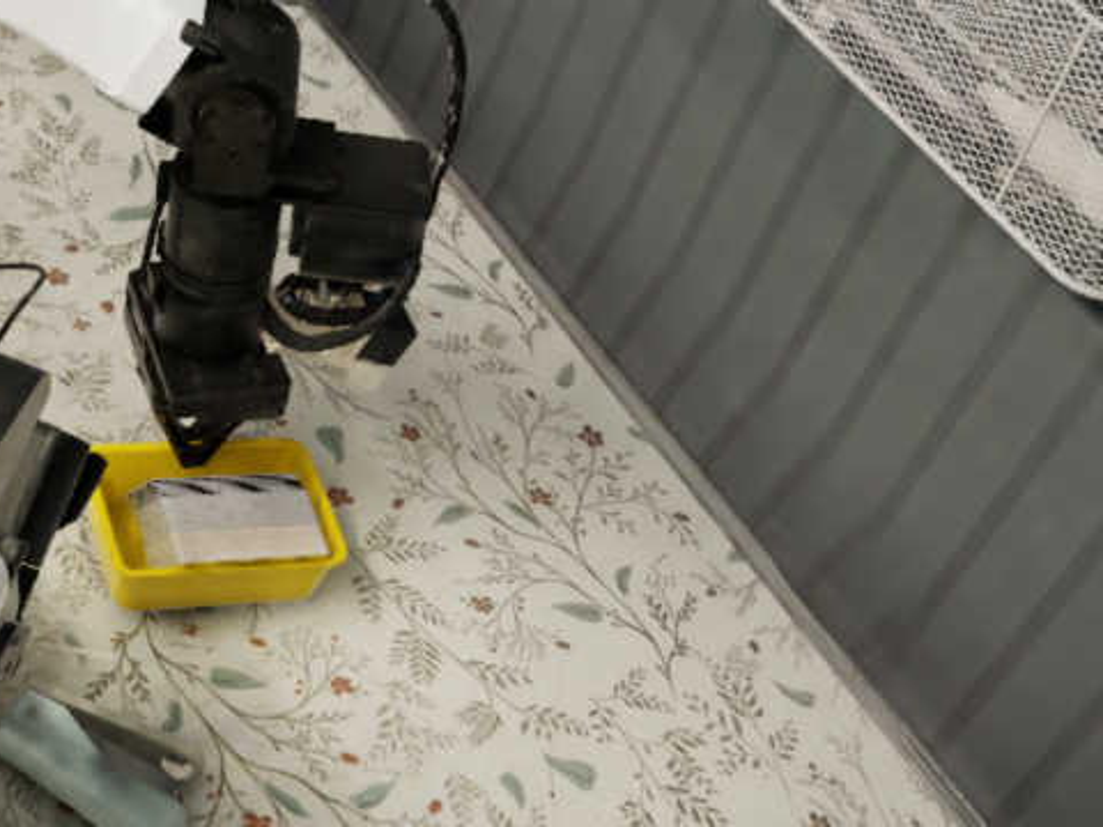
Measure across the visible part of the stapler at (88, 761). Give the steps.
Actual size ≈ 9.1 cm
Opposite edges: (0, 724), (174, 797)
Size in the image = √((174 - 0)² + (797 - 724)²) = 189 px
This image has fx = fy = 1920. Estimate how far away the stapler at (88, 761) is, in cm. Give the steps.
Distance from the camera = focal length × actual size / size in the image = 1920 × 9.1 / 189 = 92.4 cm
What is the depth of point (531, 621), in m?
1.11
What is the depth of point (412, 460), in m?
1.18
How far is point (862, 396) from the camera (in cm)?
114.9
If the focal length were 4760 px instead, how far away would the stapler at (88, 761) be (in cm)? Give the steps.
Distance from the camera = focal length × actual size / size in the image = 4760 × 9.1 / 189 = 229.2 cm
